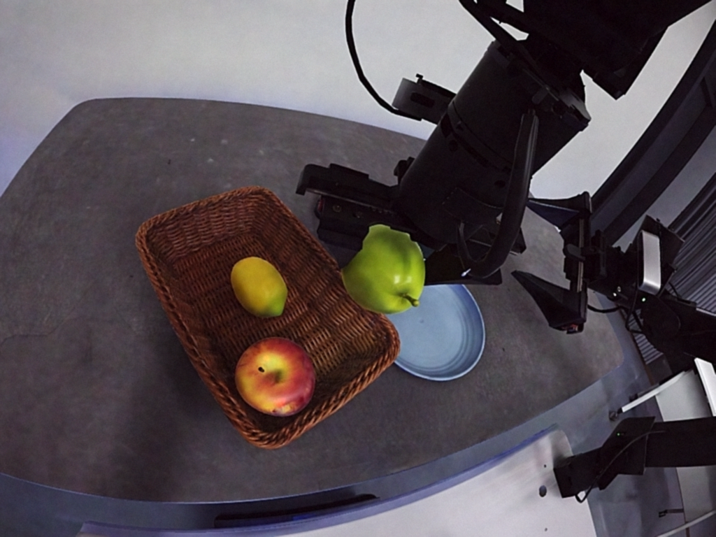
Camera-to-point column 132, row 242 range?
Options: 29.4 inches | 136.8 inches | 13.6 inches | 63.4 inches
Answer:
13.6 inches
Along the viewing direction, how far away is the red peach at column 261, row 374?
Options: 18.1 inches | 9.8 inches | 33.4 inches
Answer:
9.8 inches
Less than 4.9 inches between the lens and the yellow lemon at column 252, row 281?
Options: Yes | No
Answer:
No
